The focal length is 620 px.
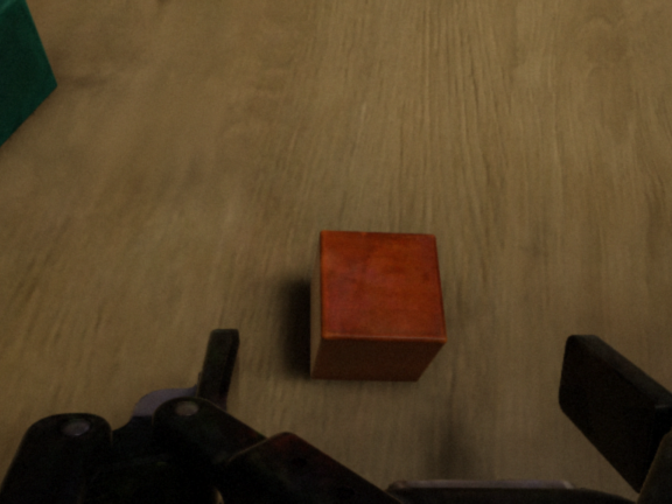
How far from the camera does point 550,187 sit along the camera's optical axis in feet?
0.899

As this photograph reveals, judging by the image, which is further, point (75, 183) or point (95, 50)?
point (95, 50)

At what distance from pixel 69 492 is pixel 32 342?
0.472 ft

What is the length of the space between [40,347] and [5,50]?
115mm

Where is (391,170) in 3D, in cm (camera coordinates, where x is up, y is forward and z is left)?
(3.5, 26.9, -2.4)

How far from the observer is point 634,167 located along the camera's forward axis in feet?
0.935

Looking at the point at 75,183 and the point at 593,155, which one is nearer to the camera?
the point at 75,183

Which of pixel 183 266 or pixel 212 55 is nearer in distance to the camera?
pixel 183 266

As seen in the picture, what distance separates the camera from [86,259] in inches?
9.09

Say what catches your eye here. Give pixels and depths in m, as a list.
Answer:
- orange cube (398,323): 0.190 m

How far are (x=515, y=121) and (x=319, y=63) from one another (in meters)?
0.096

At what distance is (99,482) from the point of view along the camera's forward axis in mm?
101

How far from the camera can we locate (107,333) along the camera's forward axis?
0.715ft

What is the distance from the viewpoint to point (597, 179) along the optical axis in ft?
0.916

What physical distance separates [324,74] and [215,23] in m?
0.062

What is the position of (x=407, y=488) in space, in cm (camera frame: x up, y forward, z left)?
(-3.7, 9.7, -1.1)

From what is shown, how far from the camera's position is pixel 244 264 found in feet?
0.781

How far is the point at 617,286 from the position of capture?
253mm
